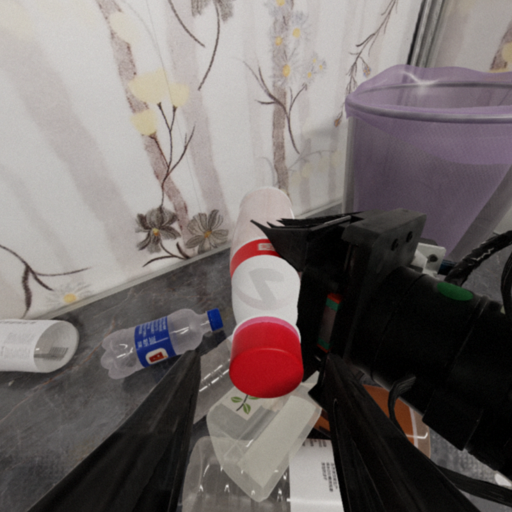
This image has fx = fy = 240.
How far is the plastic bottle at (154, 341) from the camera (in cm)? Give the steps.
Actual span ≈ 5.4 cm
Edges: (147, 322), (162, 360)
Span in the image = √((162 − 147)² + (360 − 322)²) = 41 px
Depth = focal length × actual span / span in the image = 240 × 5.4 / 41 = 31.6 cm
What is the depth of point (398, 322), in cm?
9.8
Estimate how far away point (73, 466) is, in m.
0.26
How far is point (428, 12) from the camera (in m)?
0.54
